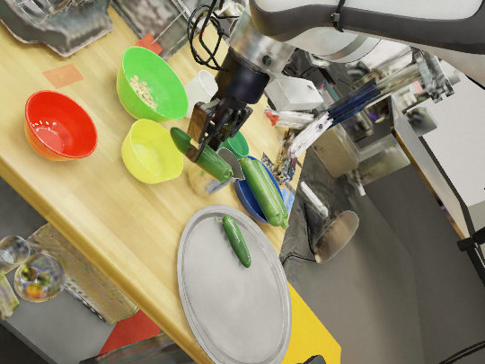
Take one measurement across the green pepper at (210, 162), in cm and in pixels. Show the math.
Real size: about 5.9 cm
Opposite edges: (201, 154), (227, 178)
Apparent size = sqrt((227 - 201)^2 + (178 - 154)^2) = 35 px
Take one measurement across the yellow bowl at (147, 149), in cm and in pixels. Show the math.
Real size: about 11.2 cm
Opposite edges: (132, 124), (166, 180)
Apparent size = sqrt((166 - 132)^2 + (180 - 124)^2) = 66 px
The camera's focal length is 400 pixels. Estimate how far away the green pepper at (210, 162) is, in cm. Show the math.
Distance from the camera = focal length * real size / apparent size = 400 * 5.9 / 35 = 67.4 cm
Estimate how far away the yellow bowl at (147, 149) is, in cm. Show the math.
Distance from the camera = focal length * real size / apparent size = 400 * 11.2 / 66 = 67.9 cm
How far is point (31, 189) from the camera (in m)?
0.548
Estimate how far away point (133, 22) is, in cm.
88.0
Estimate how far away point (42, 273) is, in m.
1.114
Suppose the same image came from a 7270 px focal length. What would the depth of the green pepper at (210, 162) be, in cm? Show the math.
Distance from the camera = focal length * real size / apparent size = 7270 * 5.9 / 35 = 1225.5 cm
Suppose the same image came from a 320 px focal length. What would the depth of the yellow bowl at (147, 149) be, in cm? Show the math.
Distance from the camera = focal length * real size / apparent size = 320 * 11.2 / 66 = 54.3 cm
